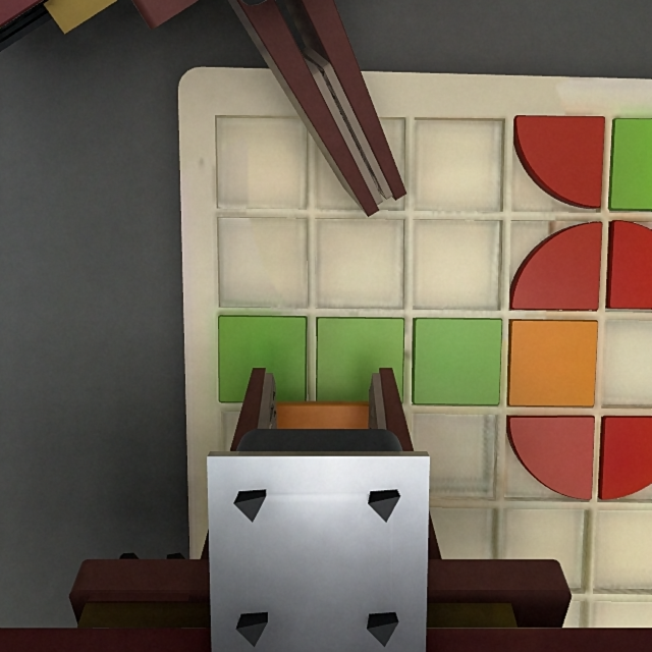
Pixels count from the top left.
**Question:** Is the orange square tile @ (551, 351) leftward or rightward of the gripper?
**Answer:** Right.

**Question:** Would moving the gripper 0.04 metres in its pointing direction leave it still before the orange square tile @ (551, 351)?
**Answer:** Nope.

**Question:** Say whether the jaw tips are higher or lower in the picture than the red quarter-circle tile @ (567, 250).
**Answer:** Lower.

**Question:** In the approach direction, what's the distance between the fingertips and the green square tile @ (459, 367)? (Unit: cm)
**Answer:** 1.9 centimetres.

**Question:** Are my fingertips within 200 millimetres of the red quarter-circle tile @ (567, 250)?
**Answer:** Yep.

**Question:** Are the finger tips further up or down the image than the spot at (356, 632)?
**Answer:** Up.

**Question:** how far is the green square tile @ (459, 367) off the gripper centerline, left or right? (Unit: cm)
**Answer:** 4.1 centimetres right.

